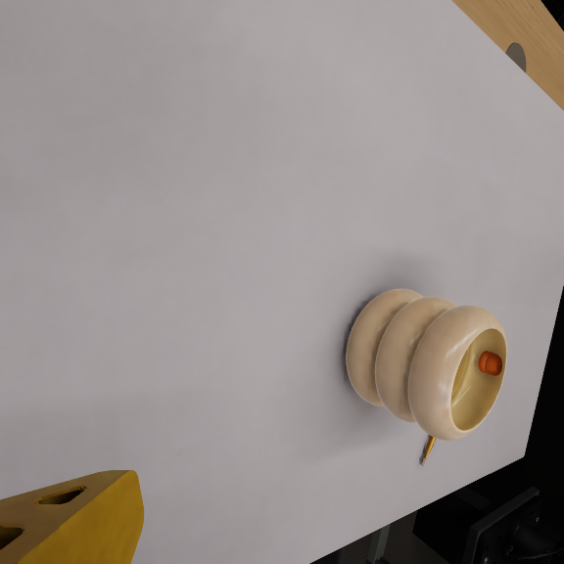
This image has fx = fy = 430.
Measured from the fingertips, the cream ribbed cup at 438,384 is 214 mm away.
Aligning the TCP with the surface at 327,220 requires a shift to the left.
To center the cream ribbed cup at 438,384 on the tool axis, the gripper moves 63 mm right and 96 mm down.
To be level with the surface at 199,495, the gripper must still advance 154 mm.
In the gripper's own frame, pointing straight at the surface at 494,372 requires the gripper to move down.
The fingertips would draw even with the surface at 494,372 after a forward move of 240 mm.
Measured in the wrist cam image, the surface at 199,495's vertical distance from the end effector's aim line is 166 mm down.
